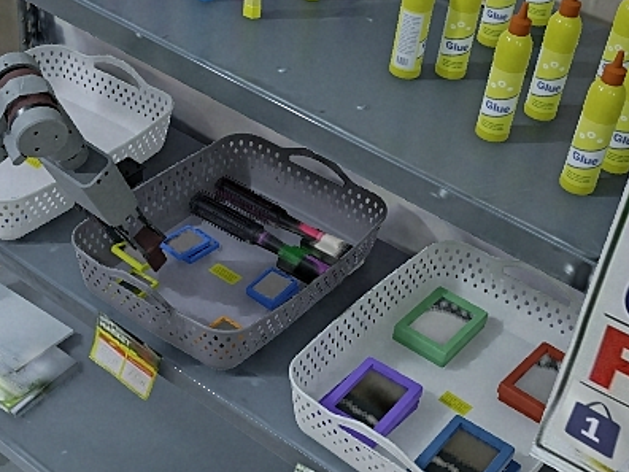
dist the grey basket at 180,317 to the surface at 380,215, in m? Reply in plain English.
The actual distance between the grey basket at 180,317 and the surface at 380,215 is close to 0.33 metres.
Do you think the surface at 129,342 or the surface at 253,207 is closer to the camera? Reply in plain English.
Between the surface at 253,207 and the surface at 129,342, the nearer to the camera turns out to be the surface at 129,342.
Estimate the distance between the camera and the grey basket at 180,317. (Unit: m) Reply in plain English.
From where the picture was taken, the grey basket at 180,317 is about 1.10 metres away.
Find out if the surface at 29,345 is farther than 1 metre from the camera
Yep
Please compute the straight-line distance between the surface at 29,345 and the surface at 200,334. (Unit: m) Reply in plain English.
As the crow flies, the surface at 29,345 to the surface at 200,334 is 0.64 metres.
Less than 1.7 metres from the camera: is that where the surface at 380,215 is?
Yep
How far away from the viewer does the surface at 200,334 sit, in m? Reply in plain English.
The estimated depth of the surface at 200,334 from the camera is 1.10 metres.
